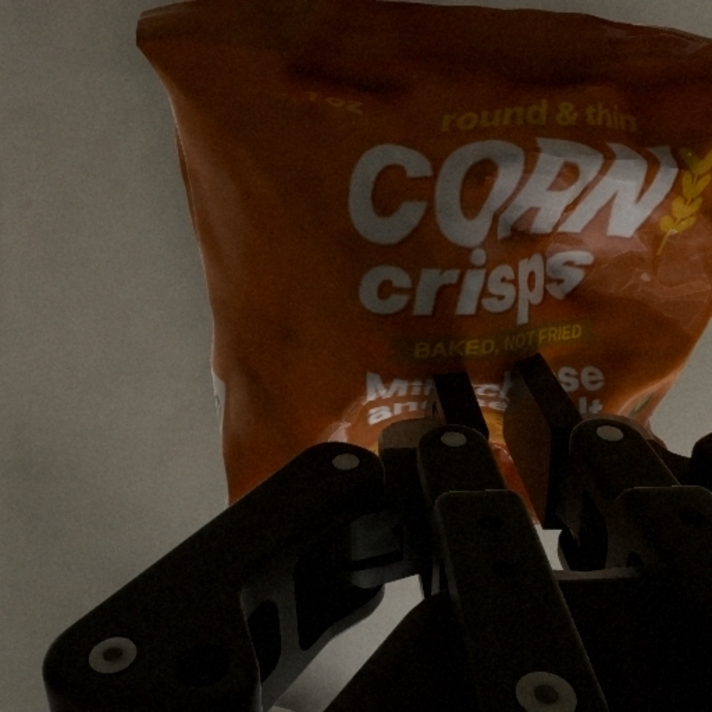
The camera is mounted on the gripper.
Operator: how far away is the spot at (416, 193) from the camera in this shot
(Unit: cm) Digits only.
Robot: 15.0
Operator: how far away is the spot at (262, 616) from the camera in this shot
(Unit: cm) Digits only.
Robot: 10.8
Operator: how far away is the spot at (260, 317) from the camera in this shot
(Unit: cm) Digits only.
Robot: 17.1
